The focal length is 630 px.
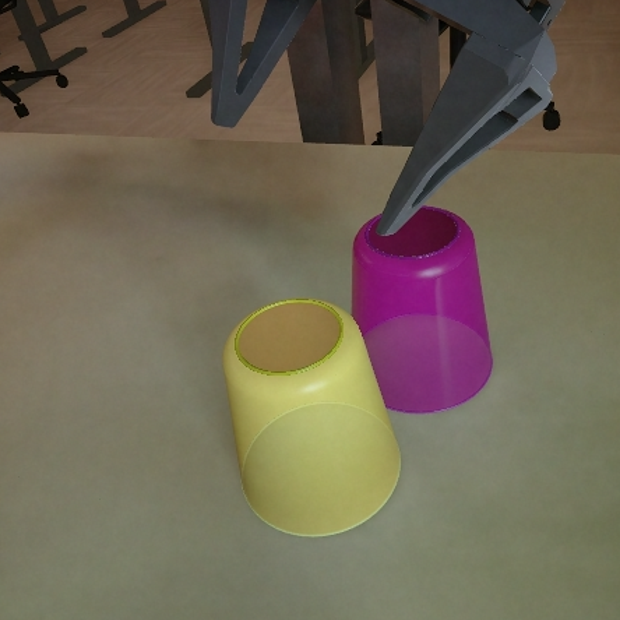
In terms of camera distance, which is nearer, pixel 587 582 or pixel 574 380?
pixel 587 582

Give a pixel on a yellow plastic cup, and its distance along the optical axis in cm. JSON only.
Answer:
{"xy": [307, 425], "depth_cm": 23.6}

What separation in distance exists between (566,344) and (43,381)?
302 mm

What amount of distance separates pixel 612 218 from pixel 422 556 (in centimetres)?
27.4

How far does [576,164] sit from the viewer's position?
47.4 cm

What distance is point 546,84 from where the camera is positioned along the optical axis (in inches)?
8.39

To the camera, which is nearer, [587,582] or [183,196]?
[587,582]

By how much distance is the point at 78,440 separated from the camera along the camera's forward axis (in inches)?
13.29

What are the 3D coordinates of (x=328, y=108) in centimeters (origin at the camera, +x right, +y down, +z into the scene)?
(2.0, -21.5, 66.7)

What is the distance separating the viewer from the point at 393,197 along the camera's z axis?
8.91 inches

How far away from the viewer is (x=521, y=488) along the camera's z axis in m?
0.274

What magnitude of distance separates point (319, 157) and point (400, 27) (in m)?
0.155

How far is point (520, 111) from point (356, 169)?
302 millimetres

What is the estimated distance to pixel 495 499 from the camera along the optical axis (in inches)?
10.71

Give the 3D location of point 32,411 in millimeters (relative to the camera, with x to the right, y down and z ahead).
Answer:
(-159, 58, 361)

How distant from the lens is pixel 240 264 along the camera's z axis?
1.448ft

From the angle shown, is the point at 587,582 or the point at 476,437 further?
the point at 476,437

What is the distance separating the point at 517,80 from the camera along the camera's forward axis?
18.4cm
